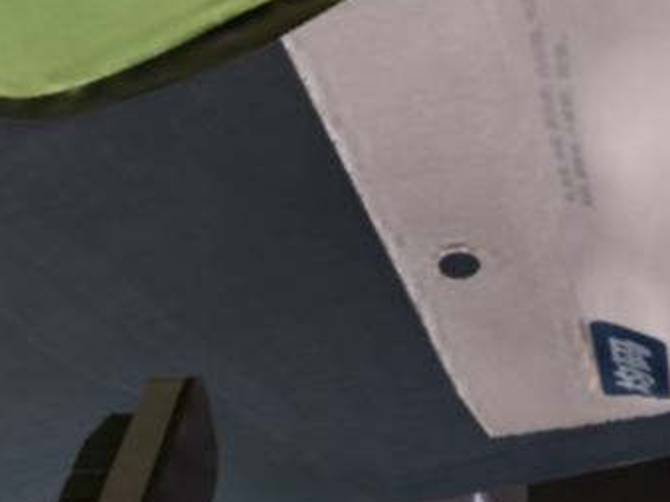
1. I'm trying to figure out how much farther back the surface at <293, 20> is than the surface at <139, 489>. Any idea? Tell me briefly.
It's 55 millimetres farther away.
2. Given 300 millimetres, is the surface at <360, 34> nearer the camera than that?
yes
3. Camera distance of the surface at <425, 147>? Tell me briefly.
It's about 183 millimetres away.
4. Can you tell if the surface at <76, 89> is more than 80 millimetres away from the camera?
yes
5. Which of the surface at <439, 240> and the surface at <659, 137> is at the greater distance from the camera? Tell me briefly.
The surface at <439, 240> is more distant.
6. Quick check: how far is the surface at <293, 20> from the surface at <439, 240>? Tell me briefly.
Around 67 millimetres, point to point.
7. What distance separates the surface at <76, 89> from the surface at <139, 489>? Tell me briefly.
They're about 99 millimetres apart.
